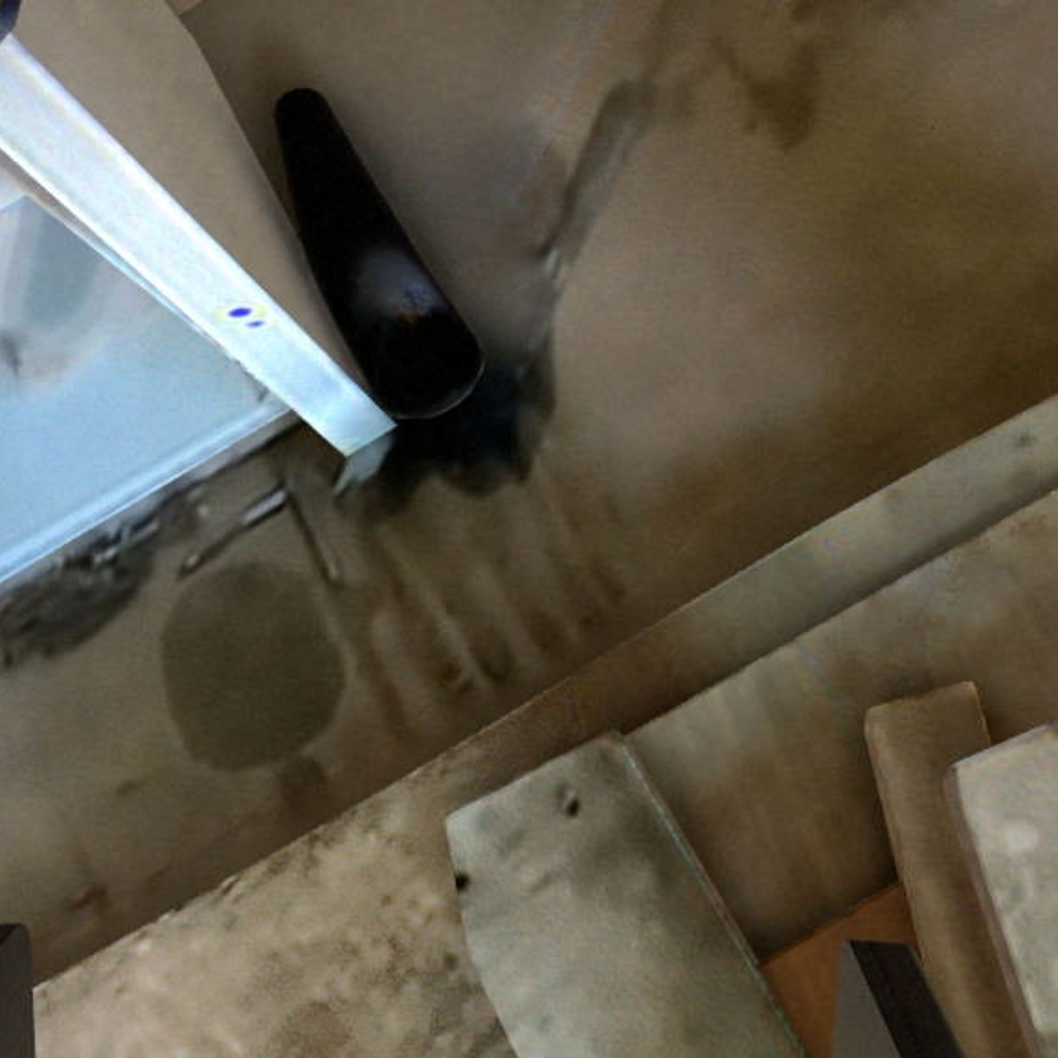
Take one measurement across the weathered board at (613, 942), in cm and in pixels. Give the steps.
True size ≈ 5.2 cm
Opposite edges: (492, 1005), (715, 889)
Size in pixels = √((715 − 492)² + (1005 − 889)²) = 251 px
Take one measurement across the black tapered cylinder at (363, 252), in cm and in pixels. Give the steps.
True size ≈ 3.0 cm
Opposite edges: (316, 283), (403, 227)
Size in pixels = √((403 − 316)² + (283 − 227)²) = 103 px
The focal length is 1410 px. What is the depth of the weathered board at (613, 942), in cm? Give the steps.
Distance from the camera = focal length × true size ÷ size in pixels = 1410 × 5.2 ÷ 251 = 29.2 cm
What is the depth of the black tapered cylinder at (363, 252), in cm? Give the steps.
Distance from the camera = focal length × true size ÷ size in pixels = 1410 × 3.0 ÷ 103 = 41.1 cm
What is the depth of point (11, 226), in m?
0.448
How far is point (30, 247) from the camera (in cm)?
44.4
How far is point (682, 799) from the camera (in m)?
0.315
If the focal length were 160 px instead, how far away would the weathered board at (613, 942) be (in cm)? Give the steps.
Distance from the camera = focal length × true size ÷ size in pixels = 160 × 5.2 ÷ 251 = 3.3 cm
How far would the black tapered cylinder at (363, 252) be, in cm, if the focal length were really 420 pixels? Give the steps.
Distance from the camera = focal length × true size ÷ size in pixels = 420 × 3.0 ÷ 103 = 12.2 cm
